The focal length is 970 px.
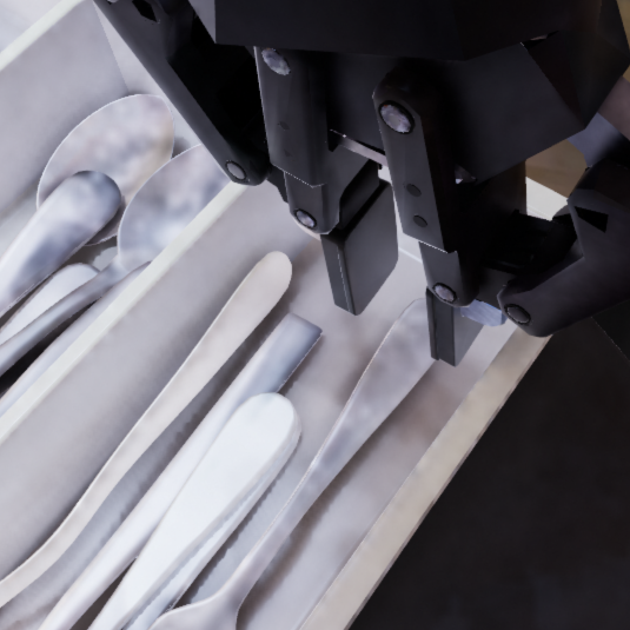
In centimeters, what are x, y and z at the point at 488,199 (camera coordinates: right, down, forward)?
(3.5, -2.3, 19.2)

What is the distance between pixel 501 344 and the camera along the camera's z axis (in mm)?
293

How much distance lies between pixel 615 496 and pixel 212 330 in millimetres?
125

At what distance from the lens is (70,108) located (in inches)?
13.33

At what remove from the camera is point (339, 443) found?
273 mm

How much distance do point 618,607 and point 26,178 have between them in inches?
9.15

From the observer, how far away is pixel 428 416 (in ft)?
0.929

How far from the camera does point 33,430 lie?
0.254 metres

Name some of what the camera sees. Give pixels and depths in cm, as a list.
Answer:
- spoon (59, 236): 31.5 cm

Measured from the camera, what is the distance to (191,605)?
253 millimetres

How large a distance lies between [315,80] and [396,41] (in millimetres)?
45

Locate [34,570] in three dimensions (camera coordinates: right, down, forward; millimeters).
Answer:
(-71, 66, 256)

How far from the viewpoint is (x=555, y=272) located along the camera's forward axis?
180mm

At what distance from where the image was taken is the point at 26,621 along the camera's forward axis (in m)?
0.265

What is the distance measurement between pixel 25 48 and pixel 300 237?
0.103 metres
